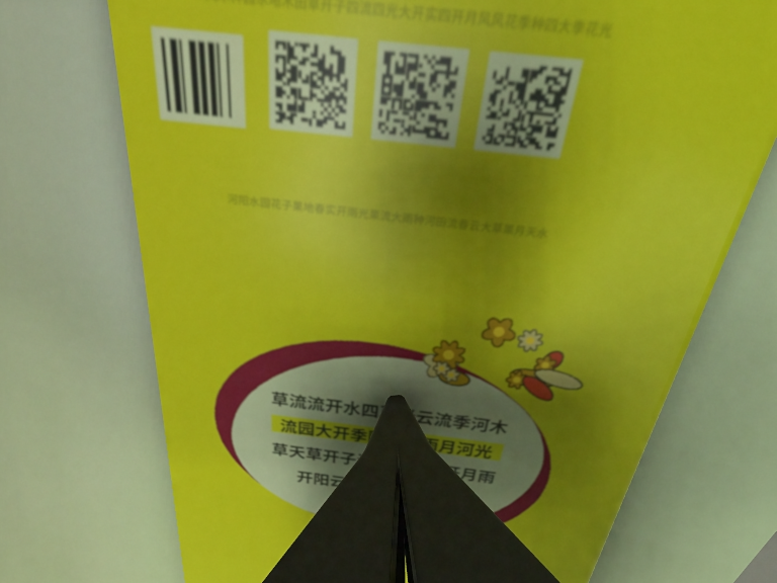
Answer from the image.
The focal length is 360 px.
For the TCP to reach the surface at 295,151, what translation is needed in the TCP frame in centimeters? Round it. Answer in JSON. Use signs: + is right and down and forward. Answer: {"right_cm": -3, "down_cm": -8, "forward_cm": 1}
Do we move right or left to line up with the surface at 335,83? Answer in JSON. Answer: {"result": "left"}
What's the spacing between the jaw tips and the surface at 385,279 in centimeters? Round it. Answer in JSON. Answer: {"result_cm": 4}
What depth does the camera see the surface at 335,83 at in centimeters? Round it. Answer in JSON. Answer: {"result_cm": 9}
From the wrist camera's point of view, how high or low is the surface at 335,83 relative to the gripper's aim in centimeters? Round it. Answer in JSON. Positive means down. Answer: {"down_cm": -9}
